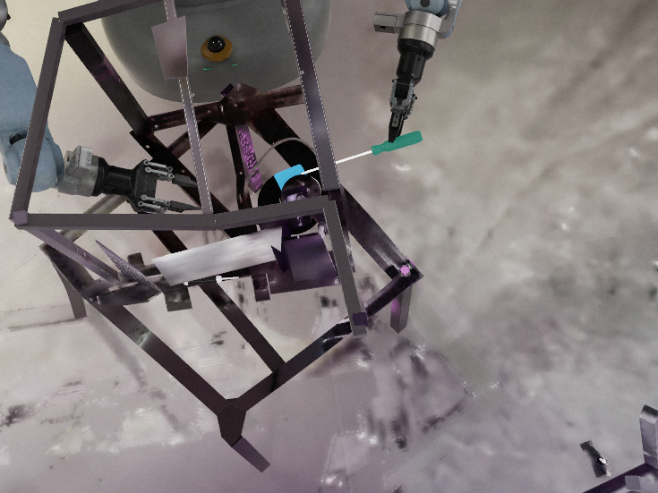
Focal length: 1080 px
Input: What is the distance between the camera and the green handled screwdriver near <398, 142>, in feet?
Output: Looks like 6.6 ft.
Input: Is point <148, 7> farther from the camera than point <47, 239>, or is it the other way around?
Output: I think point <148, 7>.
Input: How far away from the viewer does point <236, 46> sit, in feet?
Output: Close to 8.2 ft.
